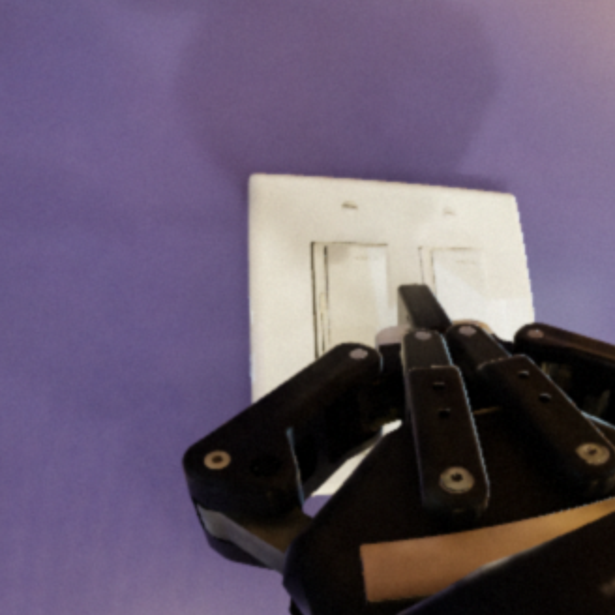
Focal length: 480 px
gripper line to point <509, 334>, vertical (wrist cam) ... Down 2.1 cm.
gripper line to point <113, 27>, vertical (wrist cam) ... Up 11.5 cm.
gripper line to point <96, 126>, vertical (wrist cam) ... Up 6.7 cm.
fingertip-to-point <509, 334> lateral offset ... Right 4.9 cm.
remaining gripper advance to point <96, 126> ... 3.6 cm.
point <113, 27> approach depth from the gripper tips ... 6.9 cm.
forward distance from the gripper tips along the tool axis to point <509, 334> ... 1.6 cm.
